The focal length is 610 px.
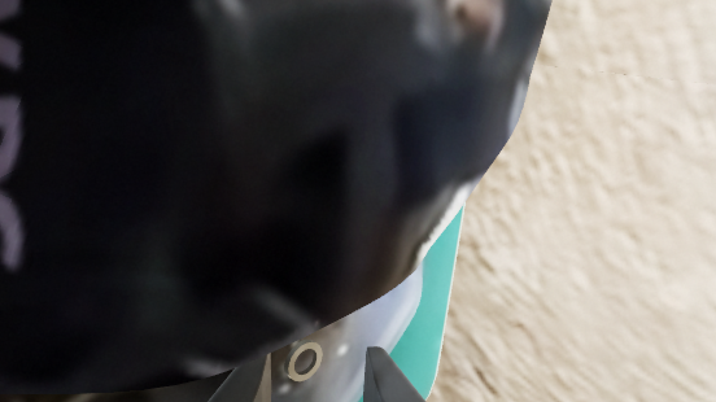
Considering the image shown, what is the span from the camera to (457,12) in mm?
80

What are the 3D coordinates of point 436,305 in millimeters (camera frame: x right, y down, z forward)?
(21, 28, 162)

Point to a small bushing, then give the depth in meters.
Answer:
(317, 350), 0.127 meters

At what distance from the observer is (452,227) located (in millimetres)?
158

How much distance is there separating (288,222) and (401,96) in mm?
23

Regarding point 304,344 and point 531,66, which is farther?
point 304,344

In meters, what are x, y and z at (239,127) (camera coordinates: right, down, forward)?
(-0.012, -0.008, 0.062)

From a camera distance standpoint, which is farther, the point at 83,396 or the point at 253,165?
the point at 83,396

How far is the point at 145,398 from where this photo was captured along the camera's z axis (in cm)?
10.2

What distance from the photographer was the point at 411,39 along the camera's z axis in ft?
0.248

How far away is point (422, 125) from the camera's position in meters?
0.076

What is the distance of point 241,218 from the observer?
5.8 centimetres

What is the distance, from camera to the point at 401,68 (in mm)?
74

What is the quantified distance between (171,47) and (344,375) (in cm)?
9.4

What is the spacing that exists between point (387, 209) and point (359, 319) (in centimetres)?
6.7

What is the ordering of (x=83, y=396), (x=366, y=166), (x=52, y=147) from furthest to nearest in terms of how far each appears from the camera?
(x=83, y=396), (x=366, y=166), (x=52, y=147)

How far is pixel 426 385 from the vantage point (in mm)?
170
